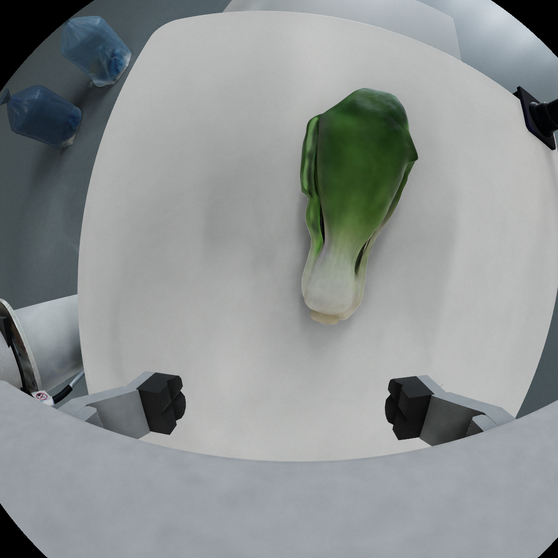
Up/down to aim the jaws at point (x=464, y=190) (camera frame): up
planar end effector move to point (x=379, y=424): right: 0.092m / down: 0.114m
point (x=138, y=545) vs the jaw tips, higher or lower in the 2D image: lower
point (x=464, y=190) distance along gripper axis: 0.119m
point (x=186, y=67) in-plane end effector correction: left: 0.108m / up: 0.263m
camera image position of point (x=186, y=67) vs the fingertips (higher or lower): higher
